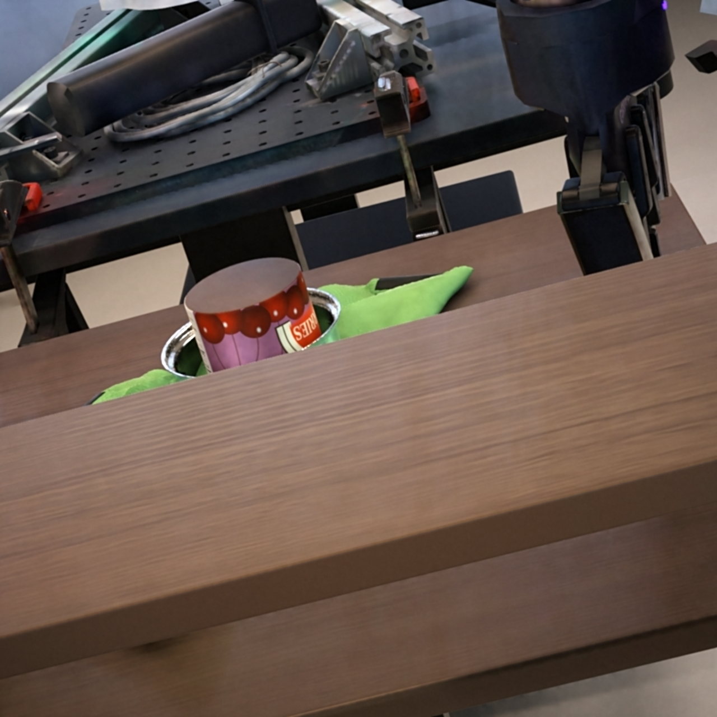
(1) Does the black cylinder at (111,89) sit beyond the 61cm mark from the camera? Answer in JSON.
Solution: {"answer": true}
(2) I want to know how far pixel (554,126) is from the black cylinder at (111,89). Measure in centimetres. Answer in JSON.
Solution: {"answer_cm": 31.6}
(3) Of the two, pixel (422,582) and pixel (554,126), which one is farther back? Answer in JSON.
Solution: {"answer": "pixel (554,126)"}
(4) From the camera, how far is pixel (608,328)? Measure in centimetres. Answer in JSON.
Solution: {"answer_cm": 59.8}
